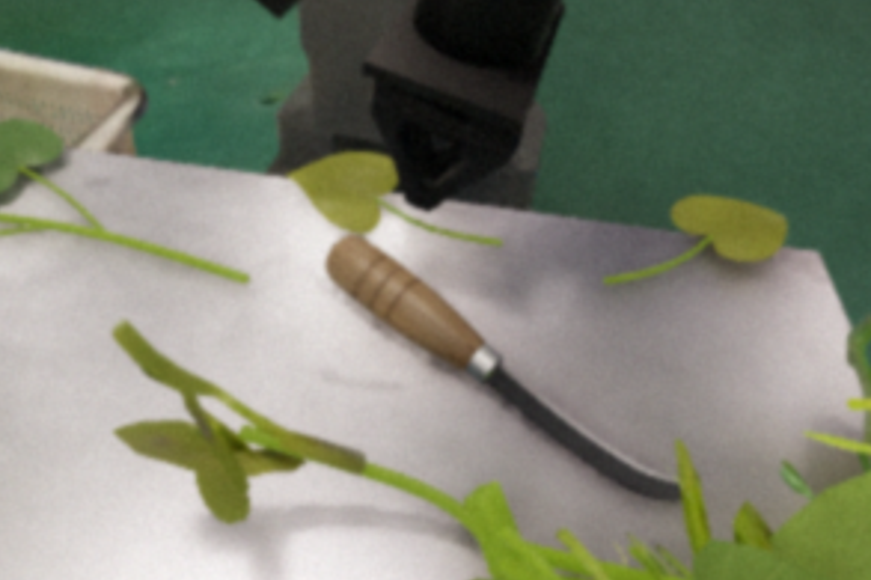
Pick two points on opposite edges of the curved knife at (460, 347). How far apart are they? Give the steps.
Physical size ≈ 17.1 cm
Edge pixels: (333, 247), (654, 499)
Size in the image = √((654 - 333)² + (499 - 247)²) = 408 px
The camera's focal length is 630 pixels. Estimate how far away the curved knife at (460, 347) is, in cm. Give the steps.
Distance = focal length · physical size / size in the image = 630 · 17.1 / 408 = 26.4 cm
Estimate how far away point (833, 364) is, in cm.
30.0
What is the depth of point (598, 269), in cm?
33.9
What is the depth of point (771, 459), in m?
0.265
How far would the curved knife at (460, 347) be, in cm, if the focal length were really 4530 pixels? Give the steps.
Distance = focal length · physical size / size in the image = 4530 · 17.1 / 408 = 189.9 cm
